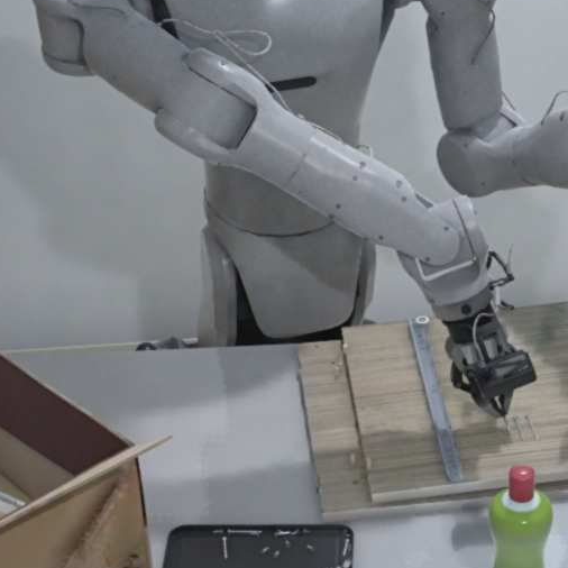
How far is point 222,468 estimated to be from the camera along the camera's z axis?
2322 millimetres

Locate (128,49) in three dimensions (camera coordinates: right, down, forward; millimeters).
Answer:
(-184, -278, 2202)

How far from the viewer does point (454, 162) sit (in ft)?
8.299

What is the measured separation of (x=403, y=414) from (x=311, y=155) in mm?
400

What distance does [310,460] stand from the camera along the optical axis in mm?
2325

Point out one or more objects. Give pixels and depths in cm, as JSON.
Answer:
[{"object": "grey metal strip", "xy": [421, 359], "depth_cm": 243.8}]

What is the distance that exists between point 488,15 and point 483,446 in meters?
0.572

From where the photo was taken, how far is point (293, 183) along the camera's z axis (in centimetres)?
214.3

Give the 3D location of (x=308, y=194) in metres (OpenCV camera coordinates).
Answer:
(0.028, -0.104, 2.146)

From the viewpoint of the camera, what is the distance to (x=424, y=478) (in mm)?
2233

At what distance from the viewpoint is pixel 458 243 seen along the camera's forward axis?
214.9 cm

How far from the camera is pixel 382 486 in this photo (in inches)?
87.72

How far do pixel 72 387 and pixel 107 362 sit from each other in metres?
0.071

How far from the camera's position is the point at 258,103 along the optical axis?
2.126m

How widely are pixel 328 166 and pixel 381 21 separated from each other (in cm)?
28.9
